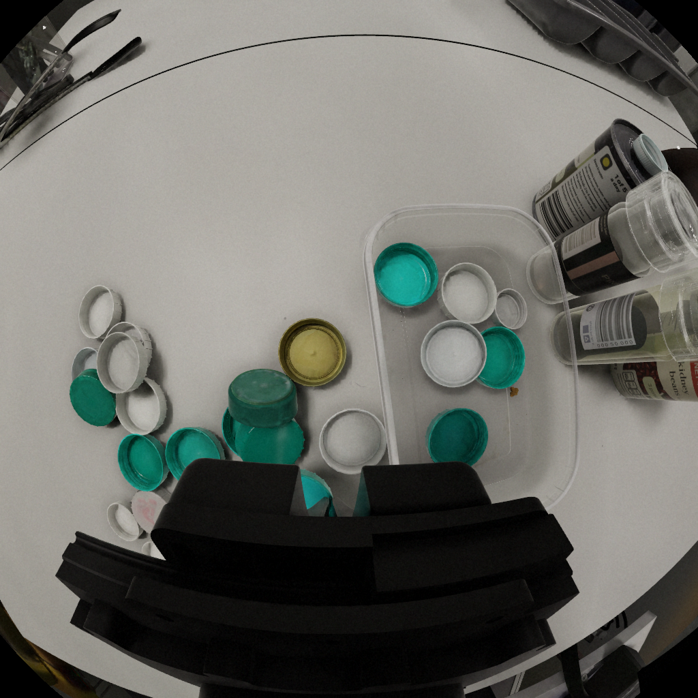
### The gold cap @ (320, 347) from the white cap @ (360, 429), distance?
Close to 2 inches.

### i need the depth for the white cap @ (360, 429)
Estimated at 7 inches.

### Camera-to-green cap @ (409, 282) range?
8 inches.

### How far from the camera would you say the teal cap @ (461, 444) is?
Around 7 inches.

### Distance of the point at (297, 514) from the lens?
Its depth is about 2 inches.

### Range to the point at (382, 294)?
I'd say 7 inches.

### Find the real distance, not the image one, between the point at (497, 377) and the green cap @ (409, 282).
It comes to 3 inches.

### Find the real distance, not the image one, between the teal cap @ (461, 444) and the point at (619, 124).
The distance is about 10 inches.

